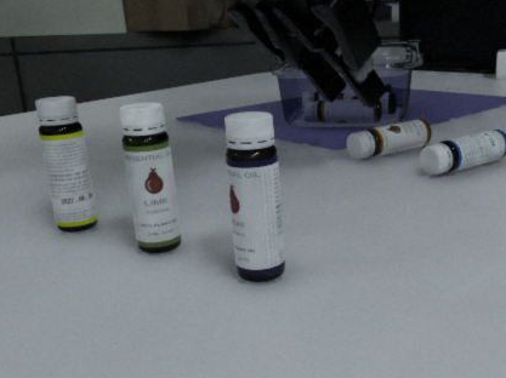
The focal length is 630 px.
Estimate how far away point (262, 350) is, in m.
0.242
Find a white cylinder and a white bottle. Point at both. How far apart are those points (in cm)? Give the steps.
White cylinder: pixel (148, 215), depth ≈ 33.0 cm
White bottle: pixel (387, 141), depth ≈ 51.9 cm
Gap in the image plane ≈ 15.4 cm
Depth gap = 51.9 − 33.0 = 18.9 cm
Straight-line distance = √(gap in the image plane² + depth gap²) = √(15.4² + 18.9²) = 24.4 cm
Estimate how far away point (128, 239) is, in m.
0.364
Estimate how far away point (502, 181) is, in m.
0.447
